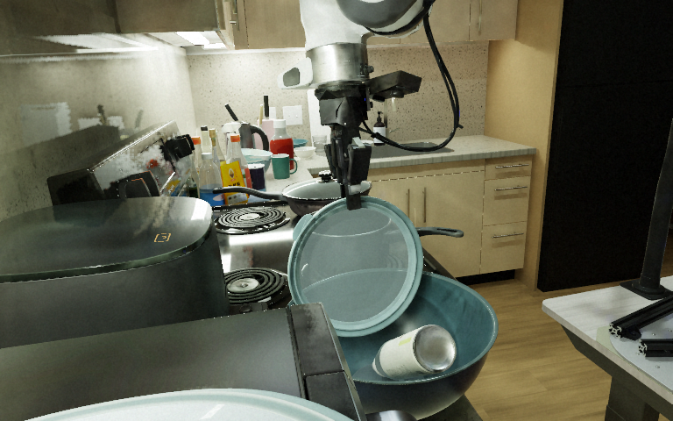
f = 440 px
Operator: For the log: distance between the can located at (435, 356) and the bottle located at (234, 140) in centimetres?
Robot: 118.7 cm
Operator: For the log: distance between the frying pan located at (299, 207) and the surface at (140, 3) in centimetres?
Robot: 72.5 cm
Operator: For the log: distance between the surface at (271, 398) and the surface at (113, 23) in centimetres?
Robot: 126.4 cm
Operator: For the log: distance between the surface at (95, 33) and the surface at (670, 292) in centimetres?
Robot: 146.6 cm
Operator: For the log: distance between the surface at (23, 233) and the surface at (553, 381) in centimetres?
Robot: 203.6 cm
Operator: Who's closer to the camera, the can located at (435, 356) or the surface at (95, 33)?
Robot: The can located at (435, 356)
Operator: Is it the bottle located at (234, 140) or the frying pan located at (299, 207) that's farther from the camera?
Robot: The bottle
